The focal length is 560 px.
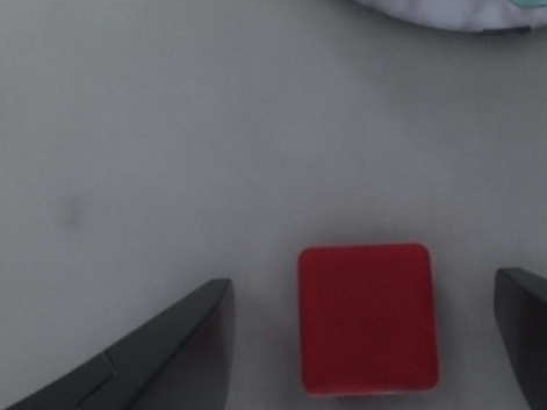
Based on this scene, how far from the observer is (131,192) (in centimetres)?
13.6

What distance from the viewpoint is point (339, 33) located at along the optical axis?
0.449ft

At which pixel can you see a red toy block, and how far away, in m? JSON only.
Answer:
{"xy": [340, 333], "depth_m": 0.101}

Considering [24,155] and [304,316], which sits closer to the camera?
[304,316]

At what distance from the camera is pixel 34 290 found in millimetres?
135

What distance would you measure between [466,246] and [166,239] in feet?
0.226

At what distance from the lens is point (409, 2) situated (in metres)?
0.122

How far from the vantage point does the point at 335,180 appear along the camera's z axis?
0.433ft

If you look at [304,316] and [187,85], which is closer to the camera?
[304,316]

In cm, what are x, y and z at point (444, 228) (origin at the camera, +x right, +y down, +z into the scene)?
(4.0, 0.5, 12.8)

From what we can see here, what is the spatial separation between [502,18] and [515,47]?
0.046 feet

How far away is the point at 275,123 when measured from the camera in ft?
0.443

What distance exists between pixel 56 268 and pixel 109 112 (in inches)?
1.52

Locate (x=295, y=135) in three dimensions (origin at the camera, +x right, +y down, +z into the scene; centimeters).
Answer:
(0.6, -1.7, 13.4)

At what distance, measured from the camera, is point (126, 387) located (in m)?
0.069

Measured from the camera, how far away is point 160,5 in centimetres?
14.2

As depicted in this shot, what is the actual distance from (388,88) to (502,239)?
0.044 meters
